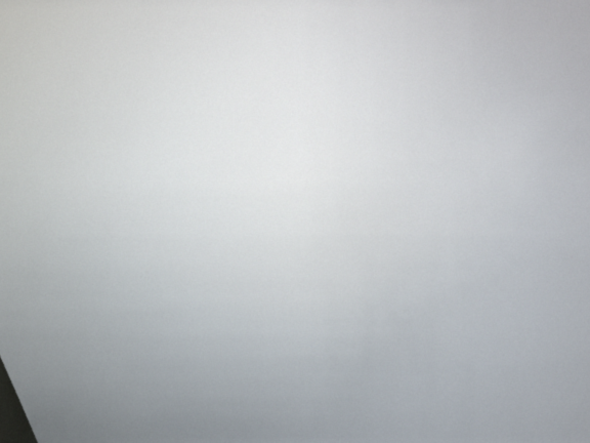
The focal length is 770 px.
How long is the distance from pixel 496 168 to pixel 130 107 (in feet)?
0.076

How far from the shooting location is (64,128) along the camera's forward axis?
0.048 metres

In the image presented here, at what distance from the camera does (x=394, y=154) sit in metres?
0.048

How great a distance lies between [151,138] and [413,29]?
0.018 meters

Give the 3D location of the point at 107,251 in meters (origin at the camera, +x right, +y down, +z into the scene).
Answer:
(-0.012, 0.002, 0.049)

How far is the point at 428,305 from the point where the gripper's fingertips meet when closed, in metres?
0.041

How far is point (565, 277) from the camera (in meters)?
0.047

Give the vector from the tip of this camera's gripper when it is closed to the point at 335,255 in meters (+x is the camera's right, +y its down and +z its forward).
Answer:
(-0.002, -0.001, -0.040)

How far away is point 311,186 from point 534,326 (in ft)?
0.054

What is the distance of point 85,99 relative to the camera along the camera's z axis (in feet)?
0.159

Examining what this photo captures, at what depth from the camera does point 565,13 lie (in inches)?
1.85

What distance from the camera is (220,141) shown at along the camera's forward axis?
0.048 m

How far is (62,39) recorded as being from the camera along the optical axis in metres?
0.048

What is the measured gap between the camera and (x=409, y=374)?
4.8cm

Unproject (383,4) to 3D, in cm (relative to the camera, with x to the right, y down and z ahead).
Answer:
(0.6, -1.3, 4.8)

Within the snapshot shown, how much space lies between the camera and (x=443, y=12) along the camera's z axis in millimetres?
47

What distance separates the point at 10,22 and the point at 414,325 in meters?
0.031

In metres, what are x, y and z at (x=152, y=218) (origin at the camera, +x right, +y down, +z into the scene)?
(-0.009, 0.000, 0.048)

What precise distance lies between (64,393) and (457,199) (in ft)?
0.090
